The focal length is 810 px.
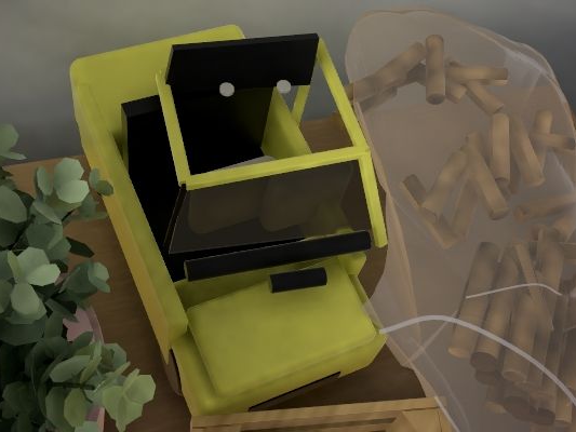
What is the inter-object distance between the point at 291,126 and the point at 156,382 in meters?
0.139

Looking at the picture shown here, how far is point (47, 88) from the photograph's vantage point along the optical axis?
0.462 meters

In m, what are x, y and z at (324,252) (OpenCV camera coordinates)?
(0.016, 0.015, 0.347)

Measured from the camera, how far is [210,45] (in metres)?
0.340

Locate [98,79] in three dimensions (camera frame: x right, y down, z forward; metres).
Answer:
(-0.090, -0.065, 0.387)

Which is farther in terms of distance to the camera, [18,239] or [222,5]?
[222,5]

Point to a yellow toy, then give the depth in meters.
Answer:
[206, 131], 0.383 meters

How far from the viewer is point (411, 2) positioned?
487mm

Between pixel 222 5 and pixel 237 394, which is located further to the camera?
pixel 222 5

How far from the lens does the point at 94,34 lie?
435mm

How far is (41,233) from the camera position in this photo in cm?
23.1

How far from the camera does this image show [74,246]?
0.293 metres

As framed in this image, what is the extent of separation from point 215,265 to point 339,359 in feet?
0.227

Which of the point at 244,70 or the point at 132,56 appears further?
the point at 132,56

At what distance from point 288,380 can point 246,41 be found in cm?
14.5

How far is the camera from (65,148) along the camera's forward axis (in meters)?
0.517

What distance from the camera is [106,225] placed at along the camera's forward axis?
1.398 ft
